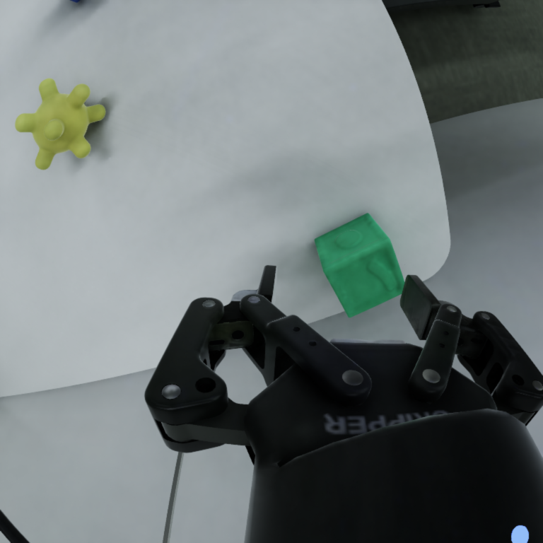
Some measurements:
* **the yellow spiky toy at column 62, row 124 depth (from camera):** 13.5 centimeters.
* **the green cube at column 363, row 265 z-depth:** 19.7 centimeters.
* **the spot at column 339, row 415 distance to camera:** 6.7 centimeters.
